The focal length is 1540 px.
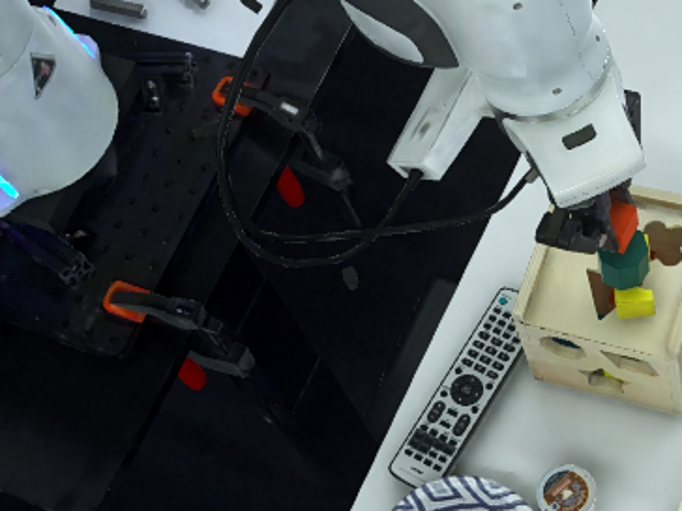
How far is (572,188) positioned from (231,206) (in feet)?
0.71

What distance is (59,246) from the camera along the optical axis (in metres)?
1.34

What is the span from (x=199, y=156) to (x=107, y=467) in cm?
29.1

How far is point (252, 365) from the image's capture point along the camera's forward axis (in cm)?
136.1

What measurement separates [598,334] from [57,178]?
1.572 ft

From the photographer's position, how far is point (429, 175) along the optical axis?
1051mm

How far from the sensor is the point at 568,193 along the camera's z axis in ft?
3.19

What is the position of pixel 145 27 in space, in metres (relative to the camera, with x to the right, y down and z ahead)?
(-0.183, -0.214, 1.459)

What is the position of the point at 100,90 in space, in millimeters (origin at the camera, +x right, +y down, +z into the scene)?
(-208, -142, 1347)

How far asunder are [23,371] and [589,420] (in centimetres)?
49.4

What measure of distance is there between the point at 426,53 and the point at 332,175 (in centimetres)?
44.6

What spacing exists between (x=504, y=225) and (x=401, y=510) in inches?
11.96

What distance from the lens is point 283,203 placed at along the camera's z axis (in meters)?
2.42

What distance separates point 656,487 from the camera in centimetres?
130.2

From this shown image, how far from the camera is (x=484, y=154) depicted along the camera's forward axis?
2374mm

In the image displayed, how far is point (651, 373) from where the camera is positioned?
1.27 metres

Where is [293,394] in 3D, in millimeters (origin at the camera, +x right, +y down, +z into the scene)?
(-55, 161, 1783)

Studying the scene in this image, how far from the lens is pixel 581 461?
1.33 metres
